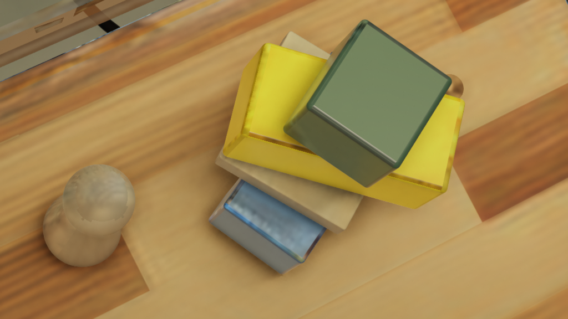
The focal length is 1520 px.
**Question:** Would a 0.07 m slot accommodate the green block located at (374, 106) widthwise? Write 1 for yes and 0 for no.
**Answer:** 1

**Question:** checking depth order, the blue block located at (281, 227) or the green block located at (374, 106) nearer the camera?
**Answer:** That would be the green block.

